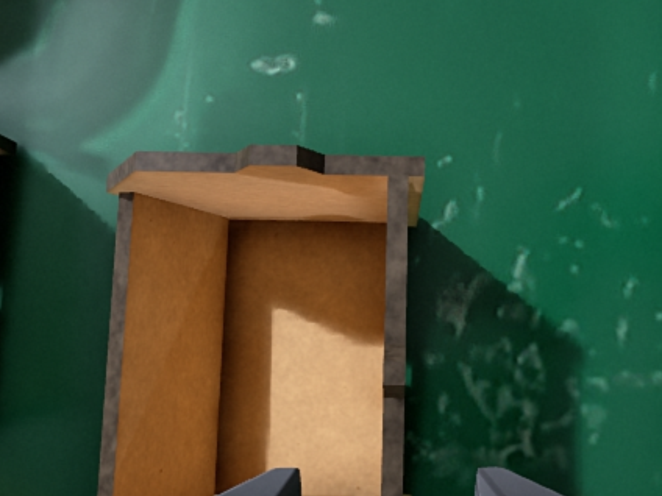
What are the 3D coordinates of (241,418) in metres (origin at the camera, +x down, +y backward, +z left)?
(0.033, -0.160, 0.017)

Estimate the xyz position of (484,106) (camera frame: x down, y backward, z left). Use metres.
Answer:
(-0.030, -0.168, -0.032)

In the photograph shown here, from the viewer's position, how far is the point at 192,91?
17.4cm

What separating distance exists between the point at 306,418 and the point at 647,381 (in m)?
0.068

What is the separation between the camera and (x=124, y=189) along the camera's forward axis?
0.132m

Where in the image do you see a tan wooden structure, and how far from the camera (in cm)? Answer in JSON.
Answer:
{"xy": [163, 417], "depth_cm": 14.2}

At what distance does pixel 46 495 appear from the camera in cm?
16.8

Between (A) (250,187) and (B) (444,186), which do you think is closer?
(A) (250,187)

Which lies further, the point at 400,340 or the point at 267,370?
the point at 267,370

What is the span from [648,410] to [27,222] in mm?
133

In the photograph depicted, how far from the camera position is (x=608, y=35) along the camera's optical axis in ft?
0.551

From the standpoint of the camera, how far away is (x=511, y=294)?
0.538ft

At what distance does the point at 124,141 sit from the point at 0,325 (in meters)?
0.045

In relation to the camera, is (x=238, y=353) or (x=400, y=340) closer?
(x=400, y=340)

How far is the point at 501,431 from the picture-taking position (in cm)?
16.2

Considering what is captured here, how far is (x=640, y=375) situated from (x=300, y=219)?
0.075 m

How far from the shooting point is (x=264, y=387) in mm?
160

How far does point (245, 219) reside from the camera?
0.163 m
